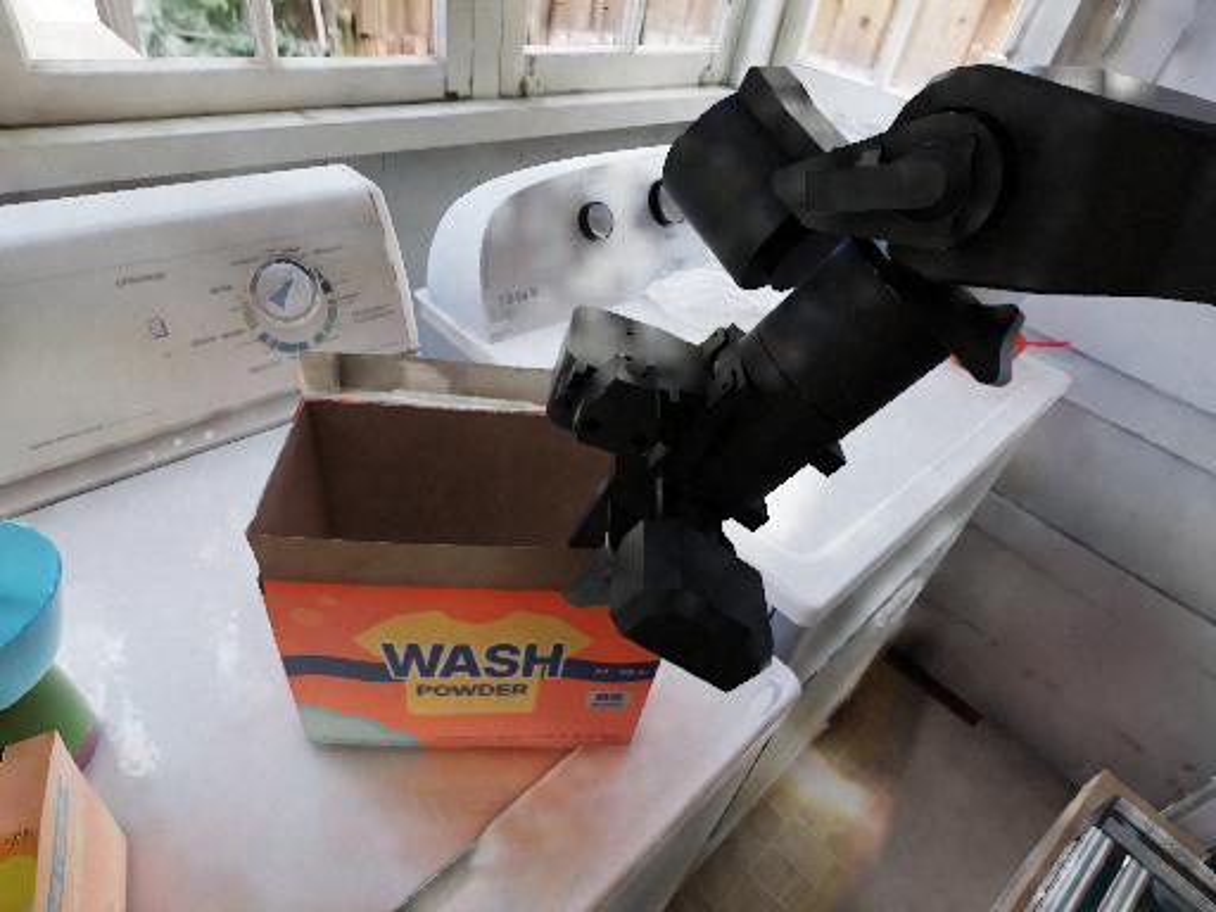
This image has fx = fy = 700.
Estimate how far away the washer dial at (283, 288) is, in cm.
67.4
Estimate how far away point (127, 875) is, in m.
0.393
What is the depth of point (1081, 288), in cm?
18.0
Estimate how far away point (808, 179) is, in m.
0.215
